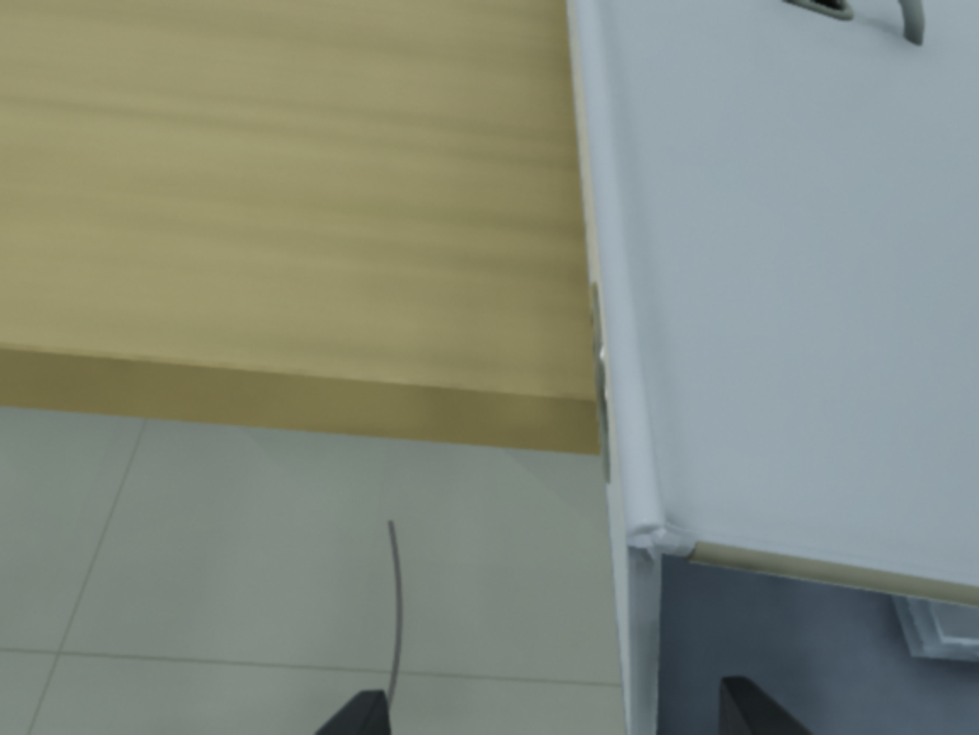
Input: From the camera, how far is the point at [726, 111]? Tell me briefly.
Output: Around 14.5 cm.
Input: The point at [685, 51] — how far ahead of the fingertips along the approach axis? Tell me briefly.
Output: Approx. 7.6 cm.
Input: What lateral and vertical jog brings the TCP onto the line toward the point at [726, 111]? Answer in a sentence.
Output: Correction is 2.7 cm to the right and 6.2 cm up.
Input: How far are you from the point at [748, 155]? Measure from the fingertips. Tell me briefly.
Output: About 8.2 cm.
Input: You're looking through the wrist camera. How would you move to aim straight at the point at [685, 51]? Answer in a sentence.
Output: Adjust 2.2 cm to the right and 7.0 cm up.
